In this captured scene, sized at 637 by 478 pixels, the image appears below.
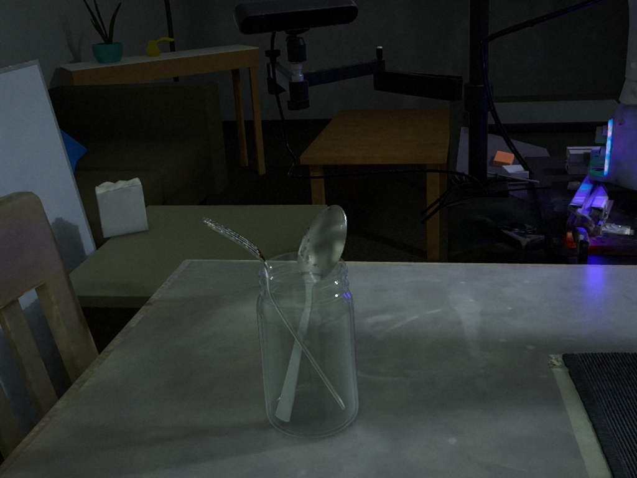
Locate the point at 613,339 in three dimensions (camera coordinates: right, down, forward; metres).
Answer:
(0.280, 0.096, 0.693)

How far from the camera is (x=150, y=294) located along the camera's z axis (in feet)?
5.21

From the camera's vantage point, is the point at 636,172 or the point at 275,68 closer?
the point at 636,172

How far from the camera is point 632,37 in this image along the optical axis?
0.96 meters

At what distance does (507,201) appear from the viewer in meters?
1.16

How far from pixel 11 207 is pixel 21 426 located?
47.91 inches

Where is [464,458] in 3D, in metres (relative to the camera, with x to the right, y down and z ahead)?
(0.109, 0.163, 0.542)

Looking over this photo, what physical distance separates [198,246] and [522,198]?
0.93 m

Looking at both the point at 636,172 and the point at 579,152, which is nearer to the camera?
the point at 636,172

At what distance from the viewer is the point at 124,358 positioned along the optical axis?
714mm

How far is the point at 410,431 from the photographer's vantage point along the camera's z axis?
22.72 inches

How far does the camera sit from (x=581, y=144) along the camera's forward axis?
1.47 meters

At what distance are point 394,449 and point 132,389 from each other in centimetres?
25.0

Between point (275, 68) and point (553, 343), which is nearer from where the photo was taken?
point (553, 343)

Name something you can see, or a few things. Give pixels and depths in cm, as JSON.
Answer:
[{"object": "fork", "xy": [253, 250], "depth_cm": 53.8}, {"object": "white container", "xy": [115, 210], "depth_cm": 193.1}, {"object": "glass container", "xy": [294, 372], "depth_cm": 55.1}, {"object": "spoon", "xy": [326, 243], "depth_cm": 56.7}]

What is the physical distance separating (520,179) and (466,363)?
60.0 centimetres

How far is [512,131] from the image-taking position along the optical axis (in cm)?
158.4

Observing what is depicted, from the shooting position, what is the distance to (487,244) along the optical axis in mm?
992
